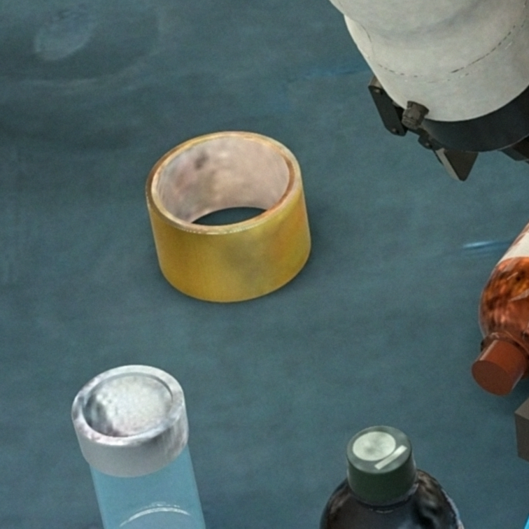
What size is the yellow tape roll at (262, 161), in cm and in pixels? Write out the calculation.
Actual span ~ 10.4 cm
Edges: (213, 133), (246, 300)
Apparent span = sqrt((246 - 213)**2 + (300 - 133)**2) = 170 px
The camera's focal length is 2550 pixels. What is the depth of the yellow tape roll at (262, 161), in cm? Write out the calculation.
Distance = focal length * actual span / apparent span = 2550 * 10.4 / 170 = 156.0 cm
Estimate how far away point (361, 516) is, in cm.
113.6
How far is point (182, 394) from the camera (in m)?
1.279
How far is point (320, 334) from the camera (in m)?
1.452
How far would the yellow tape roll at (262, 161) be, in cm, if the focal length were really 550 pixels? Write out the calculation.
Distance = focal length * actual span / apparent span = 550 * 10.4 / 170 = 33.6 cm
